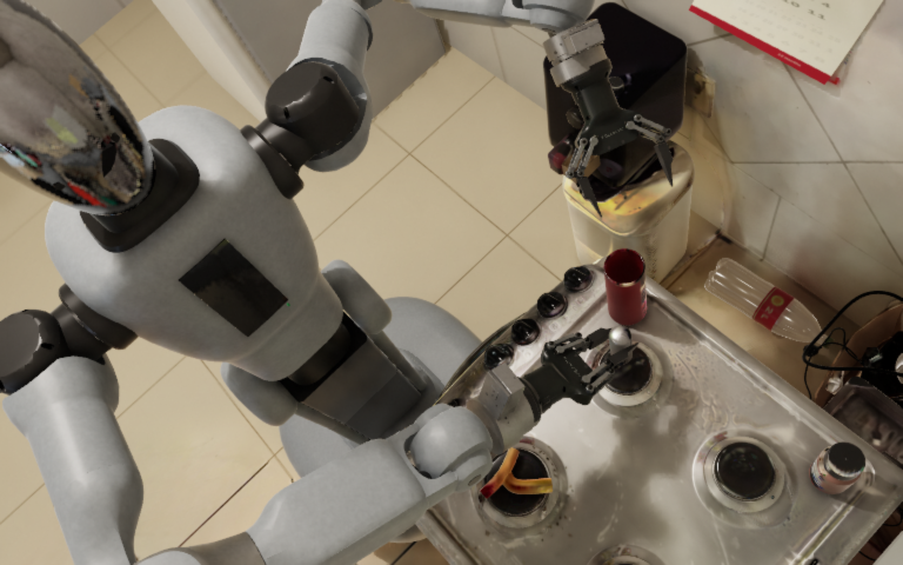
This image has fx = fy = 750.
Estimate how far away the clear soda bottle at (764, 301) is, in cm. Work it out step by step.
True size ≈ 10.2 cm
Opposite edges: (753, 320), (775, 286)
Size in pixels = √((775 - 753)² + (320 - 286)²) = 40 px
Depth = focal length · true size / size in pixels = 750 · 10.2 / 40 = 191.2 cm
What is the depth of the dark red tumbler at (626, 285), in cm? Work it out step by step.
True size ≈ 5.5 cm
Opposite edges: (605, 287), (645, 285)
Size in pixels = √((645 - 605)² + (287 - 285)²) = 40 px
Depth = focal length · true size / size in pixels = 750 · 5.5 / 40 = 103.1 cm
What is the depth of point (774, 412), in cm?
106.6
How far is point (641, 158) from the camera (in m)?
1.750
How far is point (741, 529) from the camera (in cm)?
101.3
